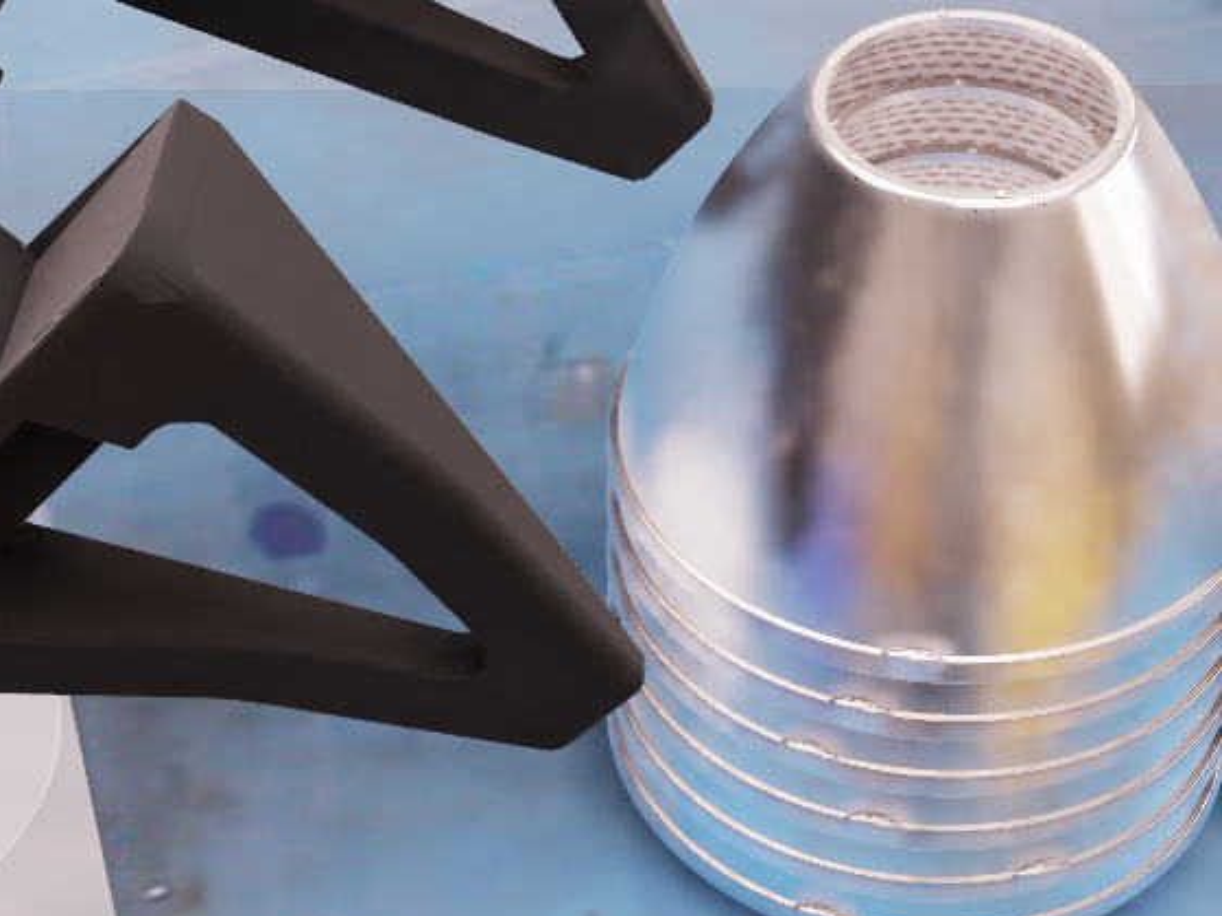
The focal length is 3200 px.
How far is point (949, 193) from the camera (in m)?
0.301
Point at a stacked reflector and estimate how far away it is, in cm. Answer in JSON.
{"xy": [877, 409], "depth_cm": 30.6}
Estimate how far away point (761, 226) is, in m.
0.312
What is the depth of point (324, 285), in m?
0.270
